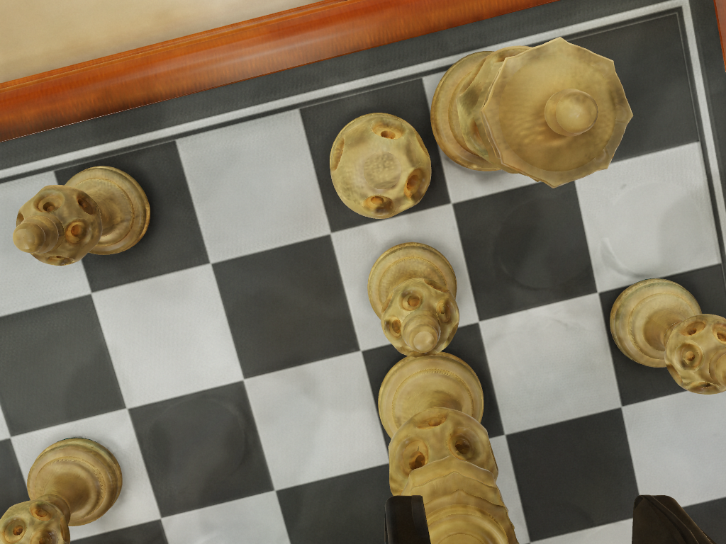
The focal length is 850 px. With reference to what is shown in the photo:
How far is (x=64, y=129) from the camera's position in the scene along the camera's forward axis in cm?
26.3

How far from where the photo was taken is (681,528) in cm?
14.3

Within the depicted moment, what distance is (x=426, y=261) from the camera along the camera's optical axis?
10.36 inches

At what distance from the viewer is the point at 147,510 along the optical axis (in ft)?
0.933

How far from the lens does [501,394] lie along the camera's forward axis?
11.03 inches

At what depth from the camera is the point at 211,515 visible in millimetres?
285

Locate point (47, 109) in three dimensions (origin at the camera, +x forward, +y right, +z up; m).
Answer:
(0.262, -0.097, 0.050)

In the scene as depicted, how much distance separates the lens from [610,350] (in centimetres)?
27.8

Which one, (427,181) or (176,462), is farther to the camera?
(176,462)

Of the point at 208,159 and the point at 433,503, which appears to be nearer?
the point at 433,503

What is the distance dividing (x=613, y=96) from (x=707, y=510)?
0.600 feet

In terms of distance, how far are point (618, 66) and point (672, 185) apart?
0.041 m

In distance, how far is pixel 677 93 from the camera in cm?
26.4

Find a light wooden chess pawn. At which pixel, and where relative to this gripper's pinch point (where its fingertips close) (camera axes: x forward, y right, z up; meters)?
(662, 318), offset (0.096, 0.060, 0.037)

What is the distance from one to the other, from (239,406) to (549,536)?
0.374 feet

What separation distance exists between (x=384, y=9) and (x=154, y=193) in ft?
0.300

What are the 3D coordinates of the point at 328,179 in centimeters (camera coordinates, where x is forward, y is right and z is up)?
(26.7, -1.1, 2.9)

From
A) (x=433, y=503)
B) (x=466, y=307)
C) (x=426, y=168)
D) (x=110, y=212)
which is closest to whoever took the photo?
(x=433, y=503)
